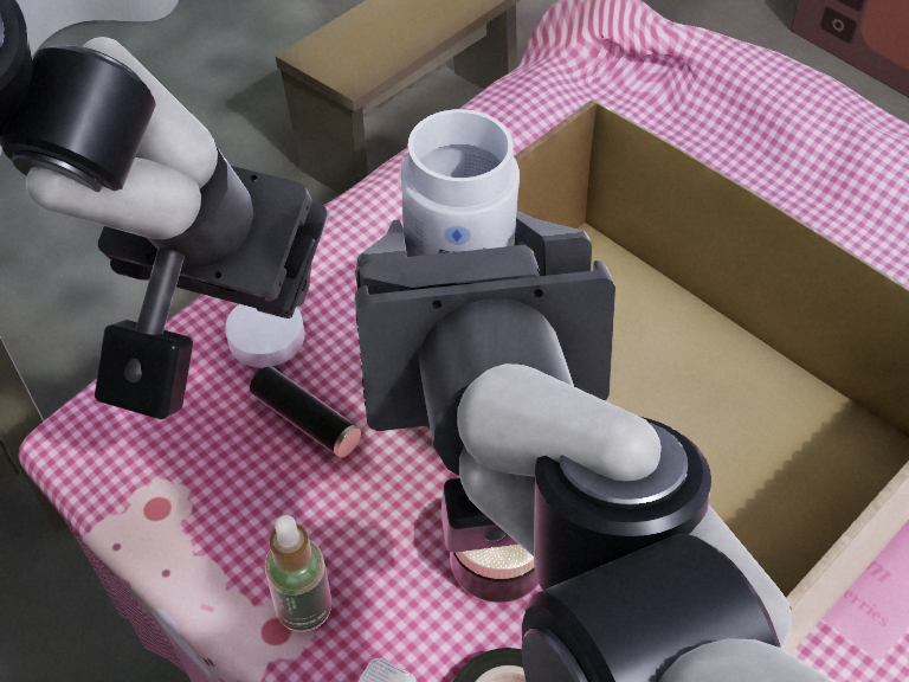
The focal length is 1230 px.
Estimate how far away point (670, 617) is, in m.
0.347
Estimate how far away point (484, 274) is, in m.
0.485
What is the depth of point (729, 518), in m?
0.706
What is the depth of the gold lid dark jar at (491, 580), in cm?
66.7
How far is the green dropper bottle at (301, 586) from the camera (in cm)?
64.7
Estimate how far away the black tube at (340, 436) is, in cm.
74.9
